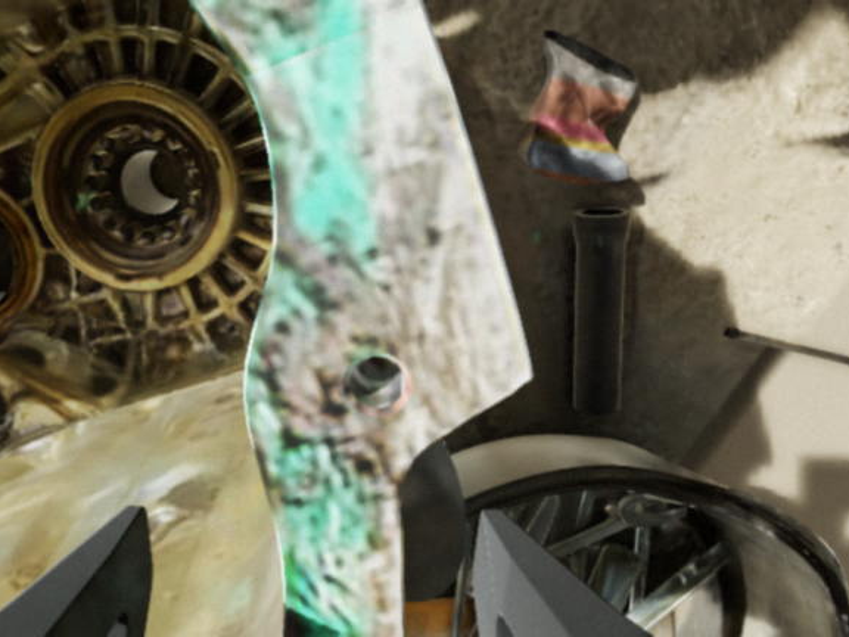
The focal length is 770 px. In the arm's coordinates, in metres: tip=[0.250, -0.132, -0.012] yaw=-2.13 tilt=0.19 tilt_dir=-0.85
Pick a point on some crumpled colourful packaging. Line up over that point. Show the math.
Crumpled colourful packaging: at (585, 101)
Going straight down, the gripper lands at: (308, 483)
Error right in the picture ≈ 0.183 m
Error up in the picture ≈ 0.062 m
Picture right, in the arm's axes = (cos(yaw), sin(yaw)) = (cos(-2.13), sin(-2.13)) = (-0.531, -0.848)
Picture up, in the arm's axes = (-sin(yaw), cos(yaw)) = (0.848, -0.531)
Move = error right × picture right + error up × picture up = 0.183 × (-0.531, -0.848) + 0.062 × (0.848, -0.531) = (-0.045, -0.188) m
New position = tip + move = (0.250, -0.132) + (-0.045, -0.188) = (0.205, -0.320) m
Length of the move = √((-0.045)² + (-0.188)²) = 0.193 m
Lined up before moving (within 0.02 m)? 0.193 ≥ 0.02, so no
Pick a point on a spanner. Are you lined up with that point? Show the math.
Spanner: at (627, 502)
Going straight down, the gripper lands at: (308, 483)
Error right in the picture ≈ 0.202 m
Error up in the picture ≈ -0.166 m
Picture right, in the arm's axes = (cos(yaw), sin(yaw)) = (cos(-2.13), sin(-2.13)) = (-0.531, -0.848)
Picture up, in the arm's axes = (-sin(yaw), cos(yaw)) = (0.848, -0.531)
Move = error right × picture right + error up × picture up = 0.202 × (-0.531, -0.848) + (-0.166) × (0.848, -0.531) = (-0.248, -0.083) m
New position = tip + move = (0.250, -0.132) + (-0.248, -0.083) = (0.002, -0.215) m
Length of the move = √((-0.248)² + (-0.083)²) = 0.262 m
Lined up (within 0.02 m)? 0.262 ≥ 0.02, so no
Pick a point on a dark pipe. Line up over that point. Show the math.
Dark pipe: at (596, 301)
Going straight down, the gripper lands at: (308, 483)
Error right in the picture ≈ 0.204 m
Error up in the picture ≈ -0.064 m (as if seen from straight overhead; perspective puts the point's pixel above the landing spot)
Picture right, in the arm's axes = (cos(yaw), sin(yaw)) = (cos(-2.13), sin(-2.13)) = (-0.531, -0.848)
Picture up, in the arm's axes = (-sin(yaw), cos(yaw)) = (0.848, -0.531)
Move = error right × picture right + error up × picture up = 0.204 × (-0.531, -0.848) + (-0.064) × (0.848, -0.531) = (-0.163, -0.139) m
New position = tip + move = (0.250, -0.132) + (-0.163, -0.139) = (0.087, -0.271) m
Length of the move = √((-0.163)² + (-0.139)²) = 0.214 m
Lined up before moving (within 0.02 m)? 0.214 ≥ 0.02, so no
